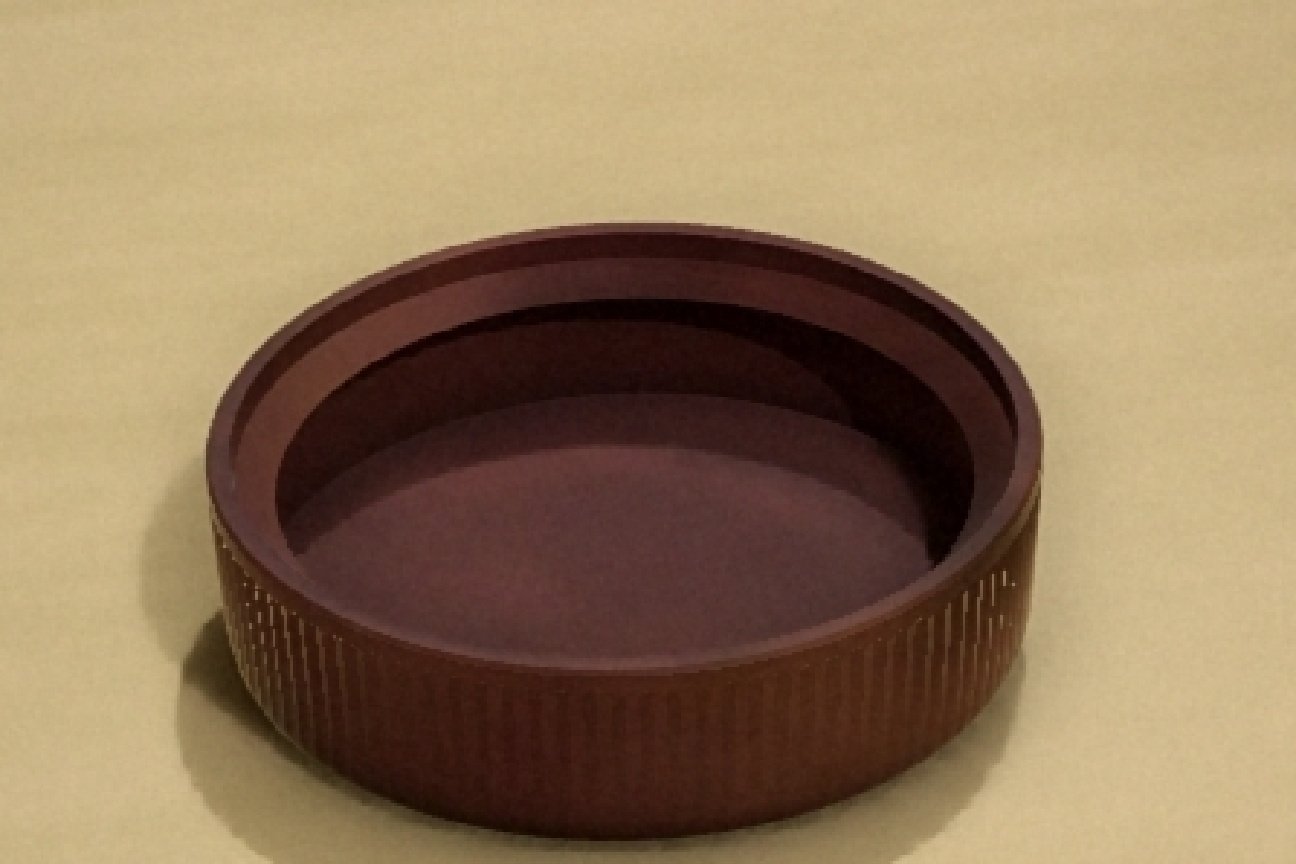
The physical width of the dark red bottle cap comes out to 4.1cm.
